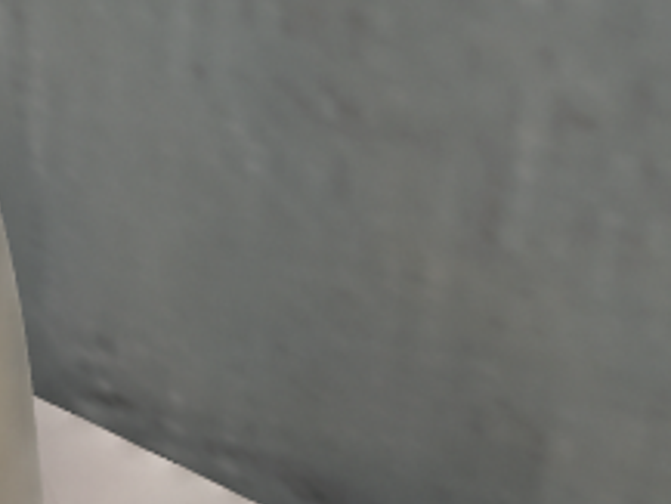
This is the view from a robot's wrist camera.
Of the surface at [638, 252] and the surface at [449, 490], the more distant from the viewpoint is the surface at [449, 490].
The surface at [456, 282] is at a depth of 24.4cm.
Between the surface at [456, 282] and the surface at [638, 252], the distance is 2.6cm.
The real-world distance between the surface at [329, 221] and the surface at [449, 490] is approximately 4.2cm.
The camera is separated from the surface at [329, 221] by 24.9cm.
Checking the surface at [134, 205] against the surface at [657, 128], the one with less depth is the surface at [657, 128].
